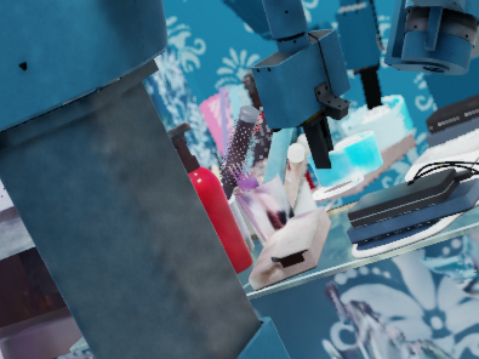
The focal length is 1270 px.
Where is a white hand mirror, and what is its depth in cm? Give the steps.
Location: (365, 251)
Edge pixels: (351, 254), (449, 225)
Apparent size = √((449 − 351)² + (254 − 225)²) = 102 px
Actual size ≈ 13.0 cm
Distance = focal length × actual size / apparent size = 1270 × 13.0 / 102 = 161.9 cm
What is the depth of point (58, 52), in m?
1.08
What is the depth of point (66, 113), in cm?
111.7
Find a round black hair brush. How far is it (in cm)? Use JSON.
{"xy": [239, 137], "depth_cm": 176.0}
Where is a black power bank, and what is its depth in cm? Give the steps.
Location: (437, 187)
Edge pixels: (418, 171), (434, 203)
Apparent size = √((434 − 418)² + (203 − 171)²) = 36 px
Actual size ≈ 4.4 cm
Distance = focal length × actual size / apparent size = 1270 × 4.4 / 36 = 155.2 cm
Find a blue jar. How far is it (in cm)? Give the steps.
Location: (360, 147)
Edge pixels: (316, 175), (379, 150)
Apparent size = √((379 − 316)² + (175 − 150)²) = 68 px
Actual size ≈ 9.0 cm
Distance = focal length × actual size / apparent size = 1270 × 9.0 / 68 = 168.1 cm
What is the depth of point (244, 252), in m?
1.74
